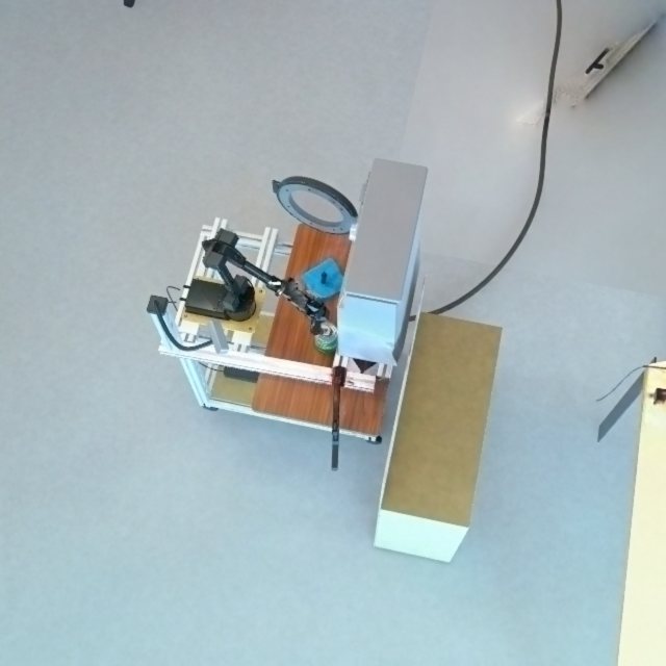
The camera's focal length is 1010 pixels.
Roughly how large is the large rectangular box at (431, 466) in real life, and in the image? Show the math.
Real size ≈ 79.6 cm
Edge pixels: (417, 555), (457, 318)
Size in pixels = √((457 − 417)² + (555 − 318)²) = 240 px
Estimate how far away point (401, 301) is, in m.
2.514
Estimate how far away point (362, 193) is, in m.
2.591
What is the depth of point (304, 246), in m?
3.022
